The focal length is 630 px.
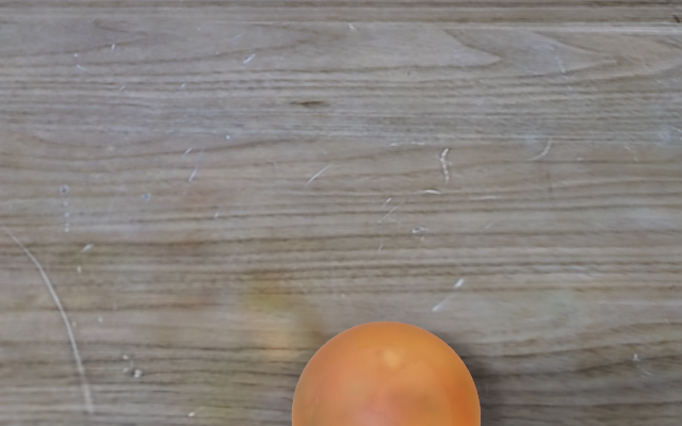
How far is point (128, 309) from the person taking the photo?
31.8 centimetres

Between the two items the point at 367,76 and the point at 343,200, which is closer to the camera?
the point at 343,200

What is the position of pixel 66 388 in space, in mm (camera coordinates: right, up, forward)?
(-132, -84, 302)

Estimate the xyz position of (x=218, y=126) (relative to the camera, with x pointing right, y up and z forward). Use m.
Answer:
(-0.070, 0.050, 0.360)

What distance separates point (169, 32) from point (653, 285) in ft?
1.026

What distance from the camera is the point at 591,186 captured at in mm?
349

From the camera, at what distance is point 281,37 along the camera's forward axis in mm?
386

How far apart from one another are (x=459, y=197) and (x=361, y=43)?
4.59 inches

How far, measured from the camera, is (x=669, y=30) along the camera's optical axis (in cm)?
39.3

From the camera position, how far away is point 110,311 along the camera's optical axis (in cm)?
31.7

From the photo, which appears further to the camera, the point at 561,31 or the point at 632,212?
the point at 561,31

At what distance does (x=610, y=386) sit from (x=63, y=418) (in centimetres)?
26.4

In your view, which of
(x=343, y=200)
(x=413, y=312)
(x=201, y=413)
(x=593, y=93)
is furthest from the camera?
(x=593, y=93)

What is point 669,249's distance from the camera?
13.21 inches

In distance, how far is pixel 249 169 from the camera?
13.77 inches

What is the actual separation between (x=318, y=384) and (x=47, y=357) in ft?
0.485

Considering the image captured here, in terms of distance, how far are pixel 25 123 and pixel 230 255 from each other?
0.146 m

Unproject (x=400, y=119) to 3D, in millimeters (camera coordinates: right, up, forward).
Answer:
(34, 54, 364)

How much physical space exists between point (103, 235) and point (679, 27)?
368 mm

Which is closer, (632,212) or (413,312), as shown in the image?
(413,312)

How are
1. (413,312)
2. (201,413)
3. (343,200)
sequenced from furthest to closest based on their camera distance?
(343,200) → (413,312) → (201,413)

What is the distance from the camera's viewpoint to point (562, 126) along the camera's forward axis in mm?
365

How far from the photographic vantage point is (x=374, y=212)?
1.119ft
